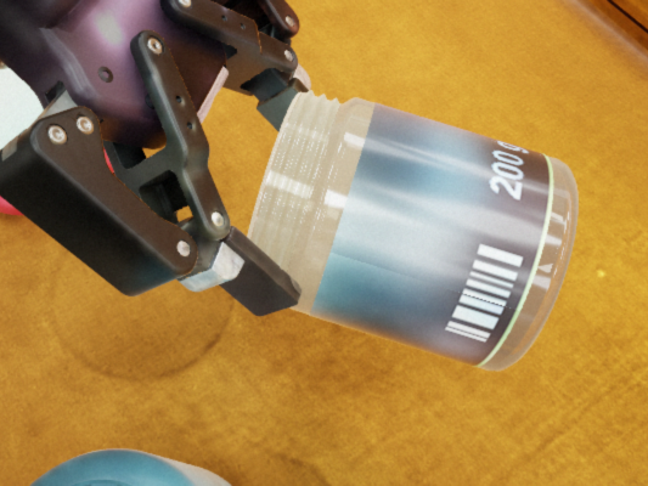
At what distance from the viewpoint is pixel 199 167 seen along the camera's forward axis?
0.216m

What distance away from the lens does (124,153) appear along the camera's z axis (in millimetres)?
228

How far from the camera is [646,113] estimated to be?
411 millimetres

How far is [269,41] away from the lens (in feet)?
0.871

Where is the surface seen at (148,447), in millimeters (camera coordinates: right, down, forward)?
(-80, 94, 311)

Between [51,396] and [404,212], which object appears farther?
[51,396]

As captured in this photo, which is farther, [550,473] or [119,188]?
[550,473]

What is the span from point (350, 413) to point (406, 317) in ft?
0.328

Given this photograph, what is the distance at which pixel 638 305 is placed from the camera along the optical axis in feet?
1.124

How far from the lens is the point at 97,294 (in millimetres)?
342

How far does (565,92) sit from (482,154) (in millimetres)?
209

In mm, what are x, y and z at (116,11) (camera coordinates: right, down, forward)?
(-65, -72, 212)

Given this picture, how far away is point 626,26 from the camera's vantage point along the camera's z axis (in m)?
0.474

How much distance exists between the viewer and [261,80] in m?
0.279

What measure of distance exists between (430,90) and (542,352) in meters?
0.170

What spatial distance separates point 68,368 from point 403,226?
19.3 cm

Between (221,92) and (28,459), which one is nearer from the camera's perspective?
(28,459)

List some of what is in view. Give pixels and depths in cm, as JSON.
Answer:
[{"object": "cylindrical container", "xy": [361, 232], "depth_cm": 22.4}]
